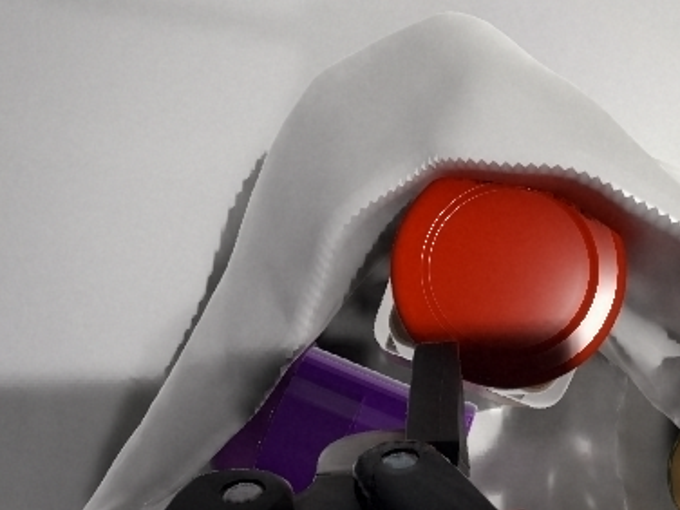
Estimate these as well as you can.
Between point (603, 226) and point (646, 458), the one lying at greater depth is point (646, 458).
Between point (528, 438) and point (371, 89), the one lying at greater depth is point (528, 438).
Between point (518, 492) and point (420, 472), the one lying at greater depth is point (518, 492).
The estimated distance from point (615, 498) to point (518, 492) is 2.7 cm.
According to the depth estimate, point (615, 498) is 26.8 cm from the camera.
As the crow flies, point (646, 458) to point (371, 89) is 14.2 cm.
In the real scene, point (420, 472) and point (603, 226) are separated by 8.0 cm, point to point.
